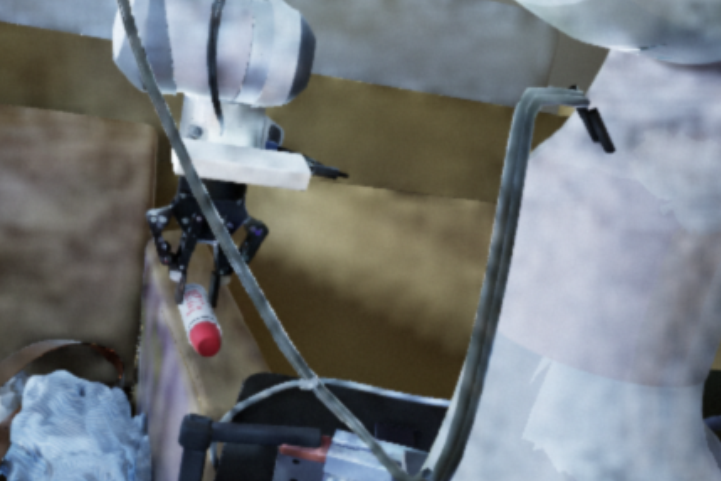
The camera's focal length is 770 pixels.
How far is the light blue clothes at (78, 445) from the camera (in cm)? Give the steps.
True size ≈ 19.1 cm
Endpoints: (15, 415), (150, 480)
Size in the image = √((150 − 15)² + (480 − 415)²) = 150 px
Distance = focal length × true size / size in the image = 770 × 19.1 / 150 = 98.0 cm
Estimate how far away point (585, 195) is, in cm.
33.4
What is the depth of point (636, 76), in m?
0.377
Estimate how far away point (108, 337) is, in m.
1.248
